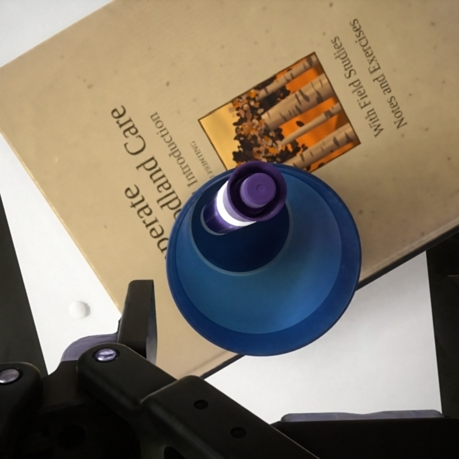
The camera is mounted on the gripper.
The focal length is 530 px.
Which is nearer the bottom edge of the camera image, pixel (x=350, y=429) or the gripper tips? Pixel (x=350, y=429)
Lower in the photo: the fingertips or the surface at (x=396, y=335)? The surface at (x=396, y=335)
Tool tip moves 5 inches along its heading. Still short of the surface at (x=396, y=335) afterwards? Yes
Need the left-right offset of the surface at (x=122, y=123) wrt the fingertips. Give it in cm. Left by 6.7 centimetres
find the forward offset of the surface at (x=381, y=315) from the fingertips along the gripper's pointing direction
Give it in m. 0.198 metres
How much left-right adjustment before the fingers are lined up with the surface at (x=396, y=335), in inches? Right by 4.8 inches
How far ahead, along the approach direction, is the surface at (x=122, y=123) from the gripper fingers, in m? 0.117 metres
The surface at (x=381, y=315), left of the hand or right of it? Right
